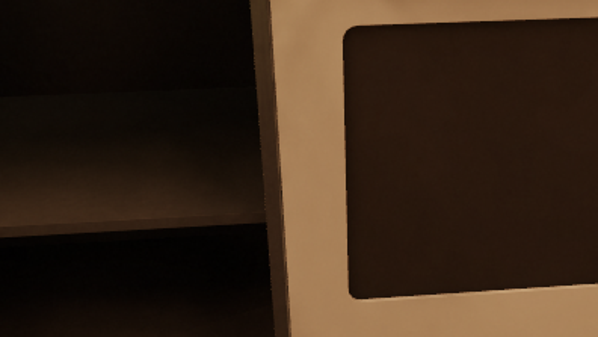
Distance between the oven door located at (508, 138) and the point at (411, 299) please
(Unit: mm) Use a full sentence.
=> Going straight from the oven door located at (508, 138) to the point at (411, 299) covers 141mm.
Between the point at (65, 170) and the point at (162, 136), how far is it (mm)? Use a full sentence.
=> The direct distance between the point at (162, 136) and the point at (65, 170) works out to 84mm.
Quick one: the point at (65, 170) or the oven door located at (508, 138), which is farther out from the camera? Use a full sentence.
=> Between the oven door located at (508, 138) and the point at (65, 170), the greater distance from the camera belongs to the point at (65, 170).
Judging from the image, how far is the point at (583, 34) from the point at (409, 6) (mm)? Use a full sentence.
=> The distance of the point at (583, 34) from the point at (409, 6) is about 115mm.
